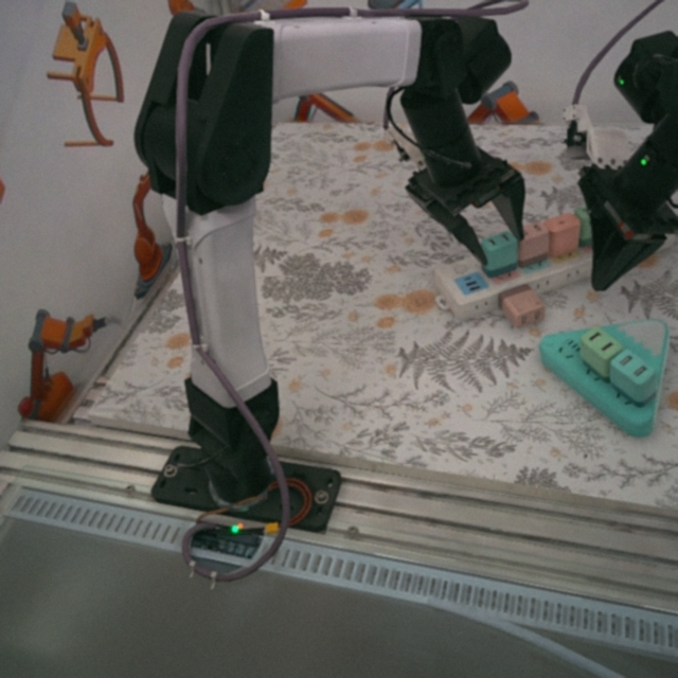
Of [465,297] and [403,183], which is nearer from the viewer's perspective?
[465,297]

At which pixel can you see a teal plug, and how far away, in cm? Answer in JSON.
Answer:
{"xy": [639, 379], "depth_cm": 69.9}

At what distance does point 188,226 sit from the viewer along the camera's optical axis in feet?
1.841

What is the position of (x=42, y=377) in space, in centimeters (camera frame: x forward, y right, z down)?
(92.7, -38.0, 5.0)

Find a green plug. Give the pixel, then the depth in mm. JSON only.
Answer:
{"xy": [602, 355], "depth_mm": 728}

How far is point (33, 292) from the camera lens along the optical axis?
0.895 meters

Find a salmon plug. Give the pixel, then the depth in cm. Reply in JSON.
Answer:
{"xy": [563, 231], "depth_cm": 88.7}

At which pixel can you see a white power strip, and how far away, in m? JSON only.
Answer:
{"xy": [453, 289], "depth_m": 0.902}

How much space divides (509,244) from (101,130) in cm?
56.9

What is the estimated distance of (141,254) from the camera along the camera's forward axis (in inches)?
43.59

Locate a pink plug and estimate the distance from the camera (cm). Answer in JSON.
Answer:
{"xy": [514, 304], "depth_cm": 86.8}

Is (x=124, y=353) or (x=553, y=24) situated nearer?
(x=124, y=353)

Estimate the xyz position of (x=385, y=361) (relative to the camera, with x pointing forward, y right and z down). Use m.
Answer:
(0.875, 0.056, 0.028)

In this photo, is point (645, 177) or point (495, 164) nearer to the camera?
point (645, 177)

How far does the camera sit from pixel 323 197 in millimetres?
1145

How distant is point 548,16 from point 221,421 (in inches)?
33.04

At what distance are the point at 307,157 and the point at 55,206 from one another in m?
0.467

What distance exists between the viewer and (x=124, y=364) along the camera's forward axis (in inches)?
37.06

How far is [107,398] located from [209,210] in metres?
0.445

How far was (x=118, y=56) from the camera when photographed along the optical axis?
1006mm

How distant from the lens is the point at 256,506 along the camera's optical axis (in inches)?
29.36

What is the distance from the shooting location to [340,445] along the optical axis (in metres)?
0.796
